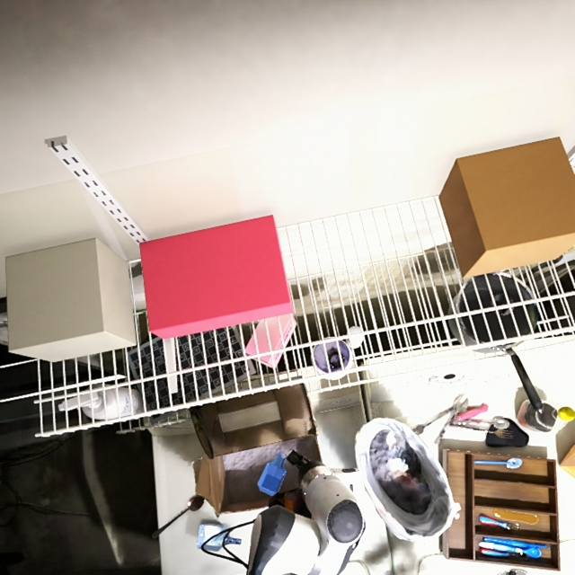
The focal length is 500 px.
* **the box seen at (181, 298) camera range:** 0.9m
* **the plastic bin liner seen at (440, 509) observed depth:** 1.3m
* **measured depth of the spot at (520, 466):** 1.5m
